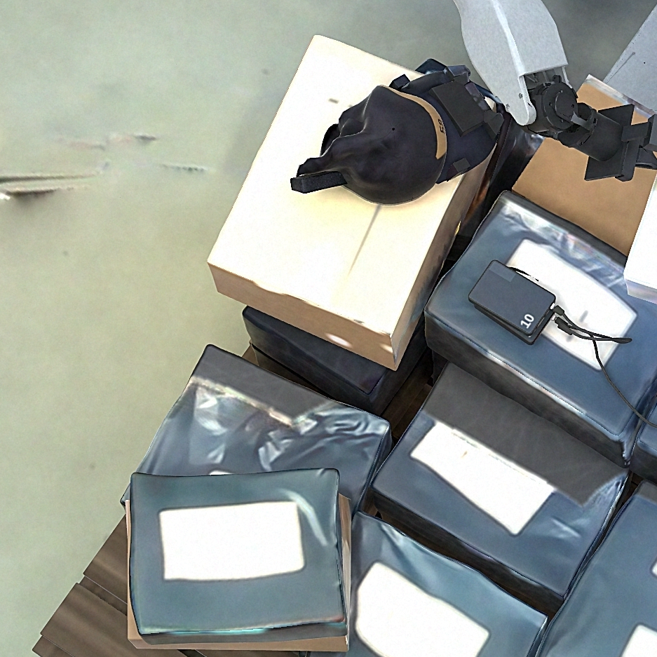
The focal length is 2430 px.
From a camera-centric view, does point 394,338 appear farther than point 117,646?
No

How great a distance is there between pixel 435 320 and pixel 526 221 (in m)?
0.202

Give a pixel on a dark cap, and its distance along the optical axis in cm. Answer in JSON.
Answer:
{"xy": [448, 101], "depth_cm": 361.4}

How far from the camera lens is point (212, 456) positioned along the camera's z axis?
3743 millimetres

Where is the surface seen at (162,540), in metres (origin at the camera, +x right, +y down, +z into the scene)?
(-0.242, 0.309, 3.543)

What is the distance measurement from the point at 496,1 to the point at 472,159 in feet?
1.531

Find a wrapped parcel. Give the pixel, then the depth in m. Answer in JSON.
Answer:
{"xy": [285, 569], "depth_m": 3.525}

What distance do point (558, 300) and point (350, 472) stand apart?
0.419 meters

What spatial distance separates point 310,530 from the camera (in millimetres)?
3538

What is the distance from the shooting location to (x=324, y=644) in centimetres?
361.3

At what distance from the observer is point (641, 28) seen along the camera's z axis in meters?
4.169

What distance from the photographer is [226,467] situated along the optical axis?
3737mm

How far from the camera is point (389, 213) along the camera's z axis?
3.629m

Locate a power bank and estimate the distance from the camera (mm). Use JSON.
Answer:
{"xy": [517, 301], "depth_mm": 3587}

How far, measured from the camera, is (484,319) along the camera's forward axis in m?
3.616

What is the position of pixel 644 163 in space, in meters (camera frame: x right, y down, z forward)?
(0.429, -0.224, 3.307)

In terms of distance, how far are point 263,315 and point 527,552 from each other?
1.811ft

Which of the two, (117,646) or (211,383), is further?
(117,646)

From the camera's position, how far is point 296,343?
3.783 metres

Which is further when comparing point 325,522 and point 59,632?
point 59,632
